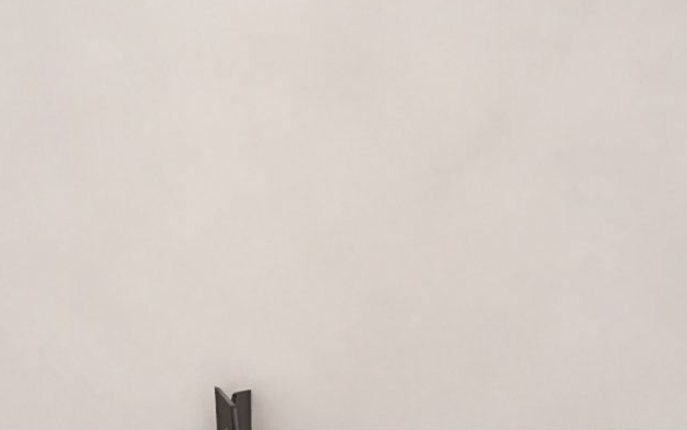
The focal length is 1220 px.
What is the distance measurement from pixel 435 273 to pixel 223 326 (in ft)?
0.07

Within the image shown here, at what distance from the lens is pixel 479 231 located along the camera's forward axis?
10.9cm

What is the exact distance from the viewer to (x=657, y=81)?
0.11 meters

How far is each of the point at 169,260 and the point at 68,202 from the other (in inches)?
0.44

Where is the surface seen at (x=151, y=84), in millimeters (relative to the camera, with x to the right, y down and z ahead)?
(-18, -12, 113)

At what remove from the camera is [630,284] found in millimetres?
107

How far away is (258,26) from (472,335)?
0.03m

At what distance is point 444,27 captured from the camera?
0.11 metres

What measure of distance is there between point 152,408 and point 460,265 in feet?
0.10

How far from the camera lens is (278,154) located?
0.365 ft

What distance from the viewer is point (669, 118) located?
106mm

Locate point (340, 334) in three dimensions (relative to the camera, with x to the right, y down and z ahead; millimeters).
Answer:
(0, 11, 111)

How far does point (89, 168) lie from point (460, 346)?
0.04 meters

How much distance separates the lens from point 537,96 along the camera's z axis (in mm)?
108

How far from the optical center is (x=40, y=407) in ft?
0.38

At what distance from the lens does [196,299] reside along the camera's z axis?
0.11 m

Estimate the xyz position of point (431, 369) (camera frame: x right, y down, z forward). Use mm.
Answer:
(8, 14, 110)
